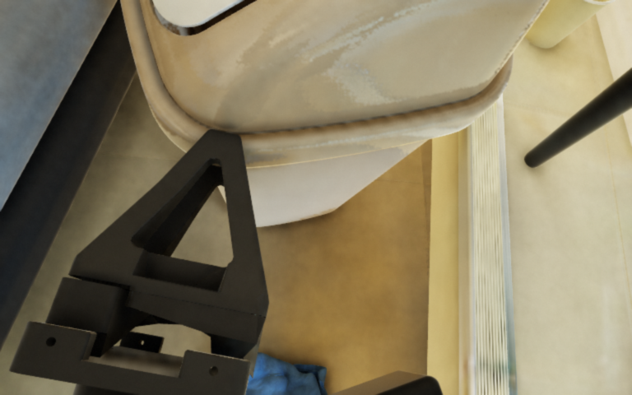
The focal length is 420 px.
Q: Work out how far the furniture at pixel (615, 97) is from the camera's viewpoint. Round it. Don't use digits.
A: thirty-two centimetres
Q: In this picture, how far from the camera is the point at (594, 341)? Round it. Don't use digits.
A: thirty-eight centimetres
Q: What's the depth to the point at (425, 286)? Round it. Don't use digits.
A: forty-six centimetres
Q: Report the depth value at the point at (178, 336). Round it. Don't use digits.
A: forty centimetres
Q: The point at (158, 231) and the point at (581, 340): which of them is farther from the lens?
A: the point at (581, 340)
